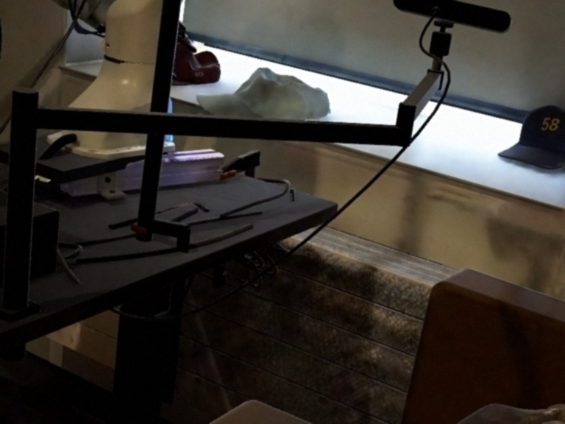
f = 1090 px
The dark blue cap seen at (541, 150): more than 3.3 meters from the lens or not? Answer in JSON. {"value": false}
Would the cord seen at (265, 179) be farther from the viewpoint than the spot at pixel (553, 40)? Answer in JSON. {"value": false}
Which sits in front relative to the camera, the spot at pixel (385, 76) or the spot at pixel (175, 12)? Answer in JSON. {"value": "spot at pixel (175, 12)"}
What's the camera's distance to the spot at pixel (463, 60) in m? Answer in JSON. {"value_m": 2.38}
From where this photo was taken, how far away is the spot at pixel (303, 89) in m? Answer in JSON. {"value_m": 2.26}
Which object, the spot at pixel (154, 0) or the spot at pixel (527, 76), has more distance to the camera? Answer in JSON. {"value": "spot at pixel (527, 76)"}
